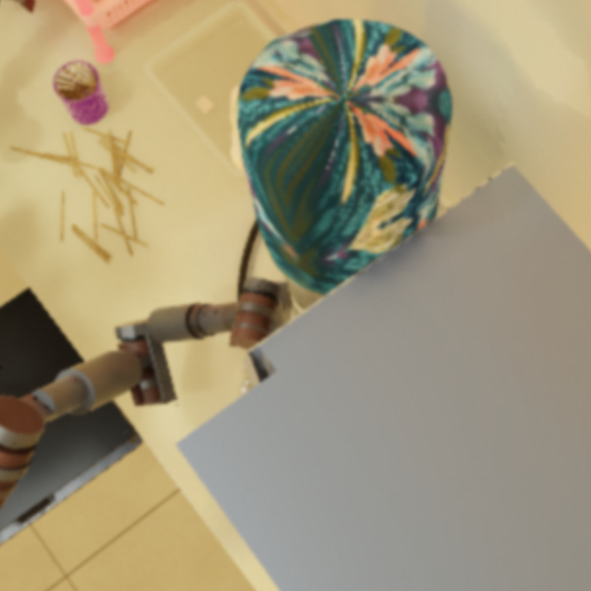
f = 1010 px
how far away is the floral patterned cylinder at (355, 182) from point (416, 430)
0.3 m.
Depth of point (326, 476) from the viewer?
1.3 m.
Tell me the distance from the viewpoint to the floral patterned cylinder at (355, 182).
1.3 m.
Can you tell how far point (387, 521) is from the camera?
1.3 m.
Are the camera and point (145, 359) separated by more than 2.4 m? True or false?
False.
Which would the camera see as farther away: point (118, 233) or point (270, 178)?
Point (118, 233).
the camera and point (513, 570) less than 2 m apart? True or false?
True.
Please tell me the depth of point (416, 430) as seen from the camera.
1.3 m.
